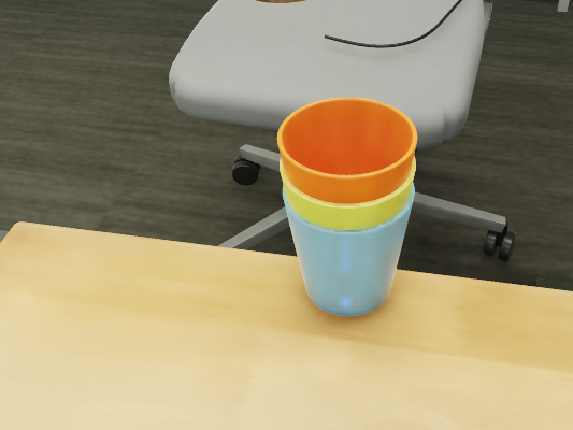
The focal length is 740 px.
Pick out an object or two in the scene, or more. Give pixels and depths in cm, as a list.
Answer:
- yellow cup (384, 205): 39.7 cm
- blue cup (339, 261): 42.4 cm
- orange cup (371, 133): 44.3 cm

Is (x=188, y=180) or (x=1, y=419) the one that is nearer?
(x=1, y=419)

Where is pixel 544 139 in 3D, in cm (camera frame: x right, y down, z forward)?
(64.8, -19.1, 184.6)

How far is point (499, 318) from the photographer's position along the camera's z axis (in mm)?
459

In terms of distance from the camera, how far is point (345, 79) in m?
1.097

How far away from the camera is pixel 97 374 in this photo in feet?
1.460

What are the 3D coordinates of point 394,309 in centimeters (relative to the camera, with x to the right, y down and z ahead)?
(6.9, 6.0, 47.0)

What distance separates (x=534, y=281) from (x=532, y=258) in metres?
0.065

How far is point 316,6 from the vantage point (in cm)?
124.9

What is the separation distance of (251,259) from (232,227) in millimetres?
1148

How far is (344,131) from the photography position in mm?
447

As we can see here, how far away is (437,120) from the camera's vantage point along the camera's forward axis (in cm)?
103.4

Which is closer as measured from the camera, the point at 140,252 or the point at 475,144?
the point at 140,252

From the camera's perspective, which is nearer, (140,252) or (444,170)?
(140,252)

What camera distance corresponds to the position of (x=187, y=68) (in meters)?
1.152

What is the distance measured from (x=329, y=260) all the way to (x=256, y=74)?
2.436ft

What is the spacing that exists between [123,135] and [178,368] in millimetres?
1574

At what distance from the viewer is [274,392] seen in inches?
16.84
